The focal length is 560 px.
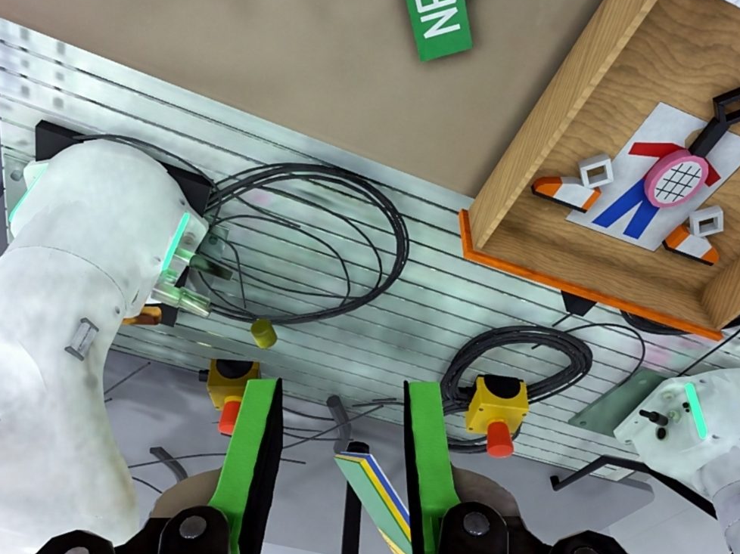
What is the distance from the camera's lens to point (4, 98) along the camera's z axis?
0.53 m

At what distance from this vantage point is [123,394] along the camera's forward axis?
0.89 meters

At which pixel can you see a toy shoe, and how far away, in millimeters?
(560, 192), 384 millimeters

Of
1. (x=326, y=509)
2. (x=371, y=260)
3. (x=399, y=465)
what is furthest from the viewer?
(x=326, y=509)

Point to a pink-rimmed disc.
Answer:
[681, 177]

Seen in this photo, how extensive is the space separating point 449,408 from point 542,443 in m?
0.21

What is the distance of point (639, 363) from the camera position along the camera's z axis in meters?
0.76

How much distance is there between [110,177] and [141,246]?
0.237 ft

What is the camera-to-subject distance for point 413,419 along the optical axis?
0.414ft

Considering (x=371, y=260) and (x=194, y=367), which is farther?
(x=194, y=367)

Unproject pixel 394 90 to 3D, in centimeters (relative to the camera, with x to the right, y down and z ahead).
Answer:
(1.6, -12.0, 35.8)

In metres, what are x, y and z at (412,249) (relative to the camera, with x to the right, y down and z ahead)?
(0.049, -0.031, 0.644)

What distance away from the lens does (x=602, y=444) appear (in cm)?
93.1

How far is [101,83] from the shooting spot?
1.695 feet

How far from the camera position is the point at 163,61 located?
1.154 feet

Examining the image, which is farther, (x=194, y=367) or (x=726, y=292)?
(x=194, y=367)

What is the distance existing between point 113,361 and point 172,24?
62.2 centimetres

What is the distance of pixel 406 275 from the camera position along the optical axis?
67.4cm

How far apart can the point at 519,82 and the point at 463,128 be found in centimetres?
4.6
